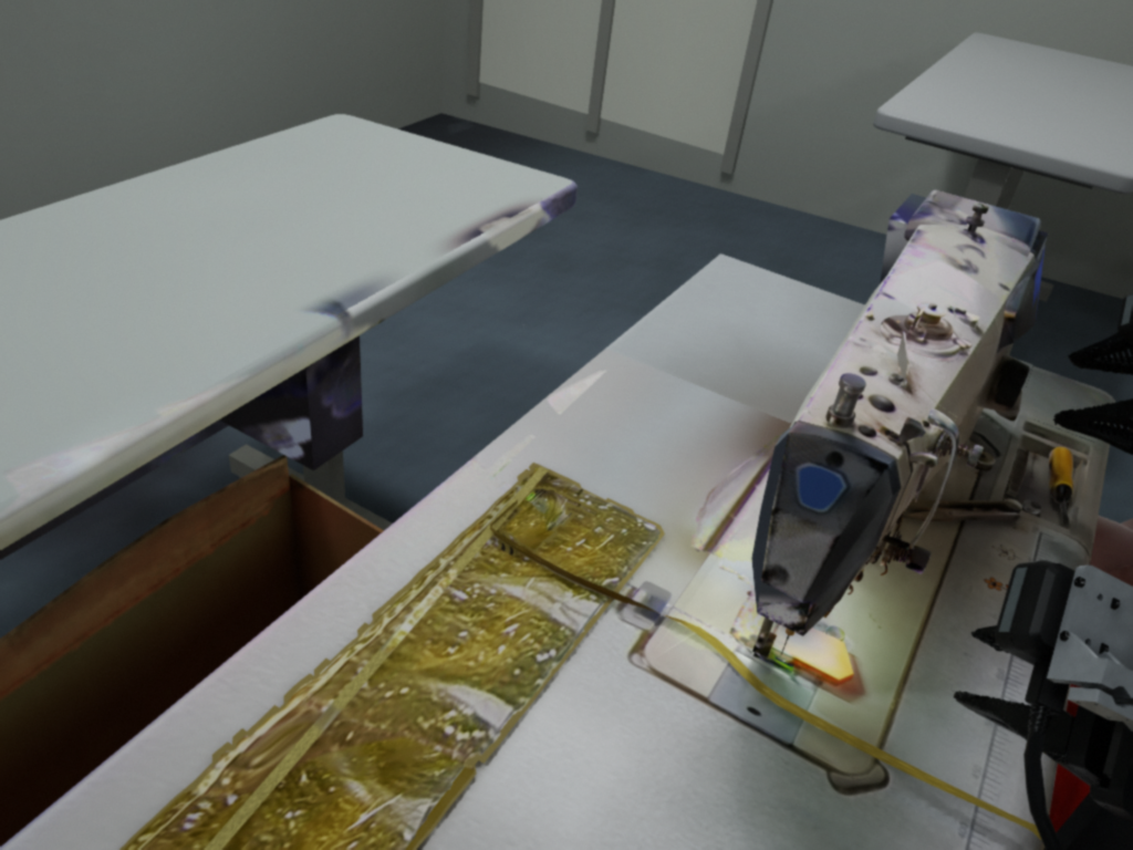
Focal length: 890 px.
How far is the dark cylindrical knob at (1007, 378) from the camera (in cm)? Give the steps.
True size ≈ 5.1 cm
Opposite edges: (993, 409), (1017, 359)
Size in pixels = √((1017 − 993)² + (409 − 359)²) = 55 px
Depth = focal length × true size / size in pixels = 890 × 5.1 / 55 = 82.5 cm
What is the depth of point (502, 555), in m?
0.723
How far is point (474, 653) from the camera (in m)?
0.640
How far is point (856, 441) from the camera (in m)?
0.529
